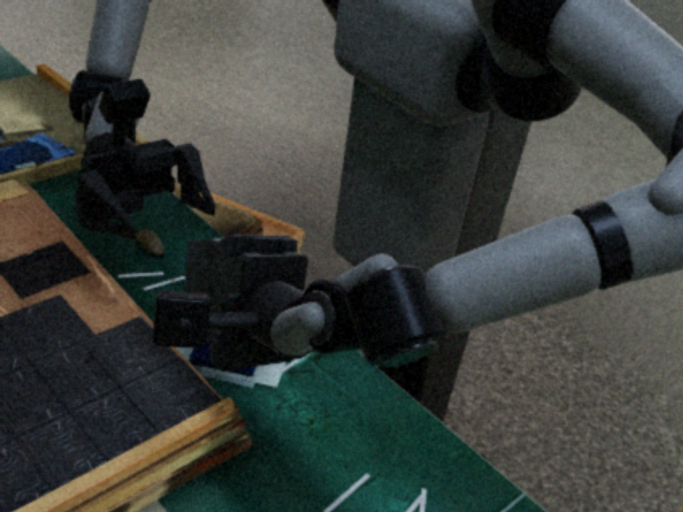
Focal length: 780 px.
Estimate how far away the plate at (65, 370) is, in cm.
76.6
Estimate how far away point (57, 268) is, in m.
0.89
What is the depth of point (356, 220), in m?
1.05
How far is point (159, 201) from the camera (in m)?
1.11
